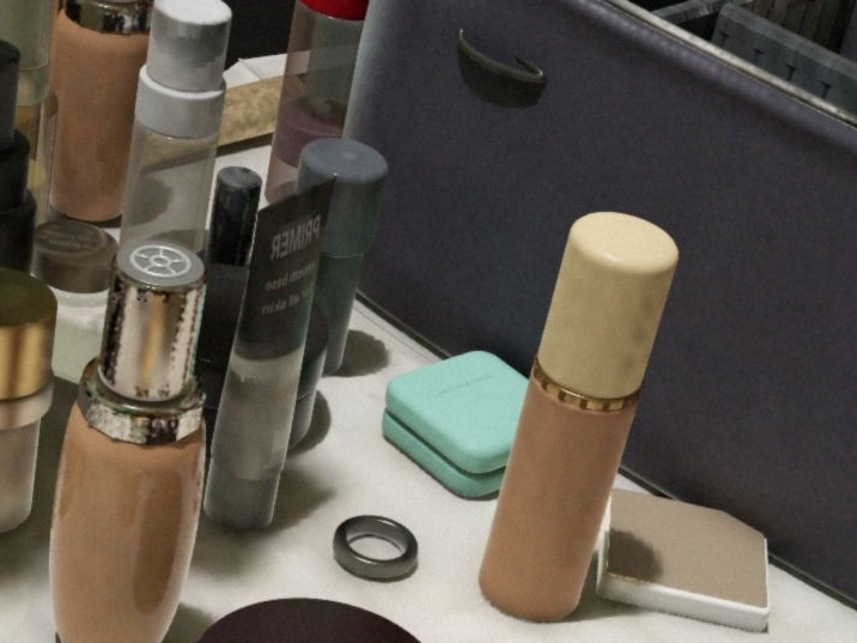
<question>Could you tell me the width of the metal ring?</question>
<answer>0.028 meters.</answer>
<question>Identify the one closer to the camera: the metal ring or the glass foundation bottle at (x=153, y=493).</question>
<answer>The glass foundation bottle.</answer>
<question>What distance separates the metal ring at (x=358, y=522) from the glass foundation bottle at (x=153, y=493)?</question>
<answer>0.125 meters.</answer>
